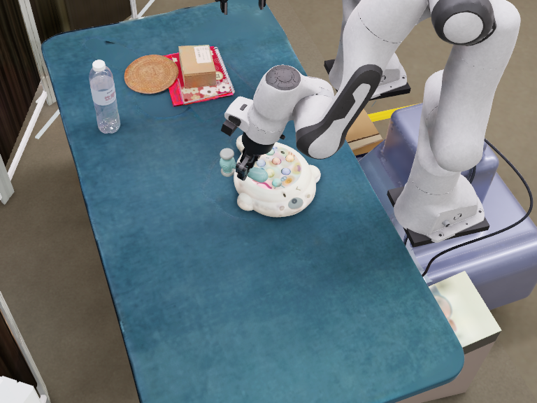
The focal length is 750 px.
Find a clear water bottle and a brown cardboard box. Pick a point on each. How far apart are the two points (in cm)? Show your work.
Clear water bottle: pixel (105, 114), depth ≈ 195.8 cm
Brown cardboard box: pixel (199, 76), depth ≈ 209.4 cm
Difference in the image plane ≈ 26.2 cm
Depth difference = 209.4 − 195.8 = 13.6 cm
Straight-line distance = √(difference in the image plane² + depth difference²) = √(26.2² + 13.6²) = 29.5 cm
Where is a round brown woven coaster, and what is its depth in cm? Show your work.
Pixel: (161, 78)
Edge pixels: (124, 74), (178, 74)
Size in pixels = 178 − 124 = 54 px
Real size ≈ 15.5 cm
Depth = focal length × real size / size in pixels = 750 × 15.5 / 54 = 215.3 cm
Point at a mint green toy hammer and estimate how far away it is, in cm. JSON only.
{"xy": [228, 171], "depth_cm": 182.0}
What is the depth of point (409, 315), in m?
1.71
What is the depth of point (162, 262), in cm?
177.5
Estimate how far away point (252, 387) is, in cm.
159.0
